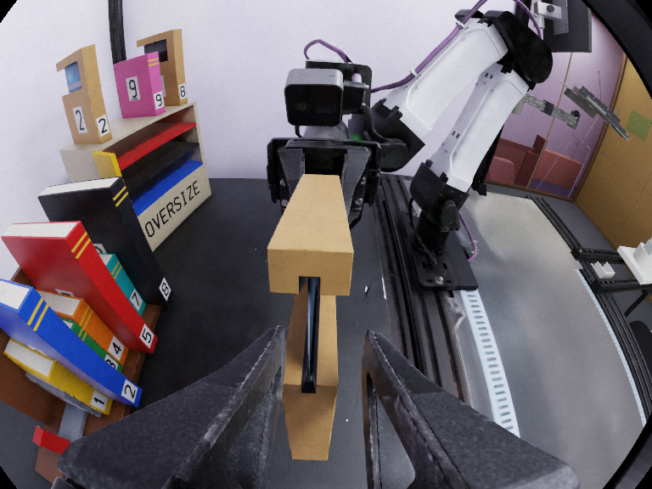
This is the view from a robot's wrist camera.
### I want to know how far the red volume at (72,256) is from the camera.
~6.7 inches

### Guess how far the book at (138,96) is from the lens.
~14.1 inches

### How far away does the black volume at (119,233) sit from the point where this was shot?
~10.1 inches

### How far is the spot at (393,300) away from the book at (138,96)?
~22.9 inches

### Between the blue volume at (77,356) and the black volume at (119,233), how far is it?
~6.0 inches

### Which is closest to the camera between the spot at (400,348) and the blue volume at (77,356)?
The blue volume at (77,356)

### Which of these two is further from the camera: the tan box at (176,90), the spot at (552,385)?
The tan box at (176,90)

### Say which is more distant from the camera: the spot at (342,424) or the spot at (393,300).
The spot at (393,300)

